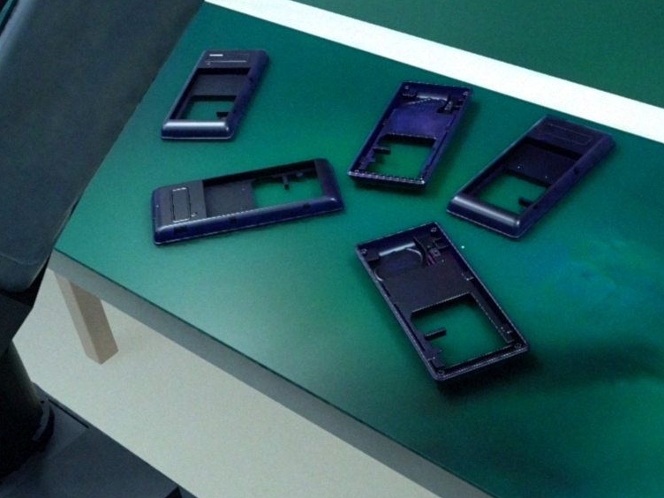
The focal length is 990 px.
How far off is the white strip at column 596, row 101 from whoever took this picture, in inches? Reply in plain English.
The depth is 28.1 inches.
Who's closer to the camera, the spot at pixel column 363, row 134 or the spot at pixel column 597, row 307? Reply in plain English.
The spot at pixel column 597, row 307 is nearer.
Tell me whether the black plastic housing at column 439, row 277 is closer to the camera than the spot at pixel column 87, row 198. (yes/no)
Yes
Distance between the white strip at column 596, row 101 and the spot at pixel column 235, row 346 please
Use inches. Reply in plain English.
13.2 inches or so.
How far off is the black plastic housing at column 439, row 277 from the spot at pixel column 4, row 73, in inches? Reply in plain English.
Roughly 11.6 inches.
